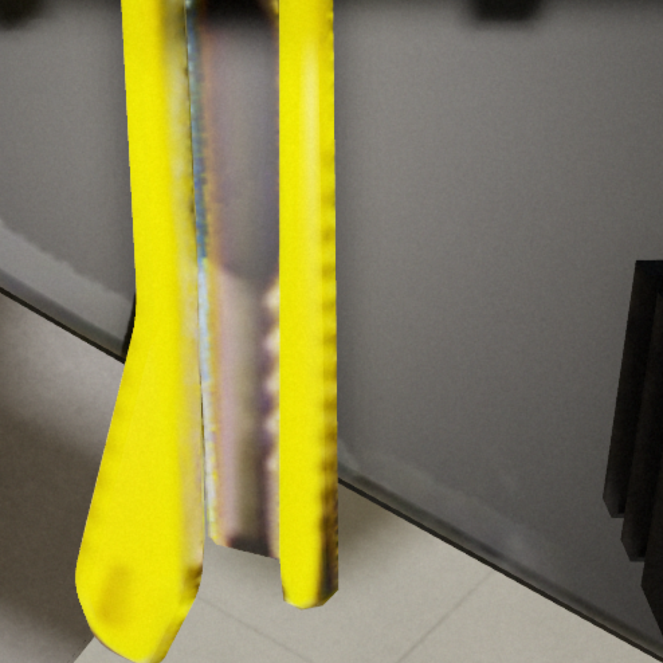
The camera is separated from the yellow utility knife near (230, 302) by 5.0 inches.
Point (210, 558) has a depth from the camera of 43.6 inches.
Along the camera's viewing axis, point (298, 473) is 5.2 inches out.
